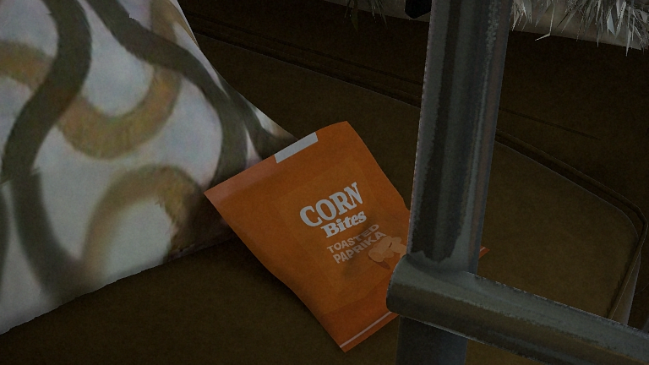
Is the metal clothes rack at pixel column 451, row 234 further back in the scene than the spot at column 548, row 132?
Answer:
Nope.
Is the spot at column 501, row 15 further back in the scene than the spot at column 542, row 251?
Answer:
Nope.
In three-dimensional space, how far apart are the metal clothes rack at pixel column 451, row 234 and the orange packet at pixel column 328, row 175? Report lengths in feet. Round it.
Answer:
Approximately 2 ft.
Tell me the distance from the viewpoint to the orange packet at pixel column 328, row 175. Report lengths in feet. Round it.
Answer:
Approximately 4 ft.
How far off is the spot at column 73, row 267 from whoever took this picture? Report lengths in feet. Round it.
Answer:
Approximately 4 ft.
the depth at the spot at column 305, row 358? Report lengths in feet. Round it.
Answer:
Approximately 4 ft.
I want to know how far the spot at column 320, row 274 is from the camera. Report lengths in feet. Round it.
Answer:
Approximately 4 ft.
